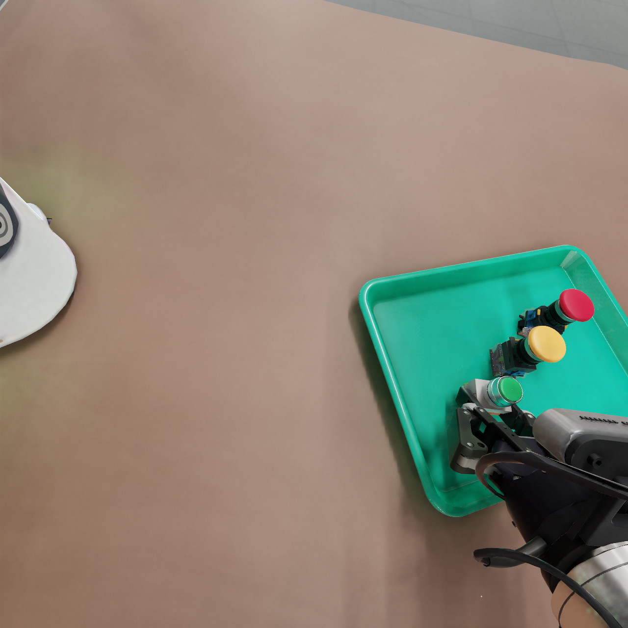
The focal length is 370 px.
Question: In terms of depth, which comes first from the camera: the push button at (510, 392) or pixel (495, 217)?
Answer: The push button at (510, 392) is closer to the camera.

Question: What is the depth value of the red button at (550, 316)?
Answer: The depth is 416 millimeters.

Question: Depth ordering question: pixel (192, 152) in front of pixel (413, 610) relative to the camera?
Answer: No.

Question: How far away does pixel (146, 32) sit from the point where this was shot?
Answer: That's 584 millimeters.

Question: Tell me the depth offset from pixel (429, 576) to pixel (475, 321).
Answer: Roughly 116 millimeters farther from the camera.

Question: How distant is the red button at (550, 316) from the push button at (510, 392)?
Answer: My estimate is 128 millimeters.

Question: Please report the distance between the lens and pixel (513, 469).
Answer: That's 285 millimeters.

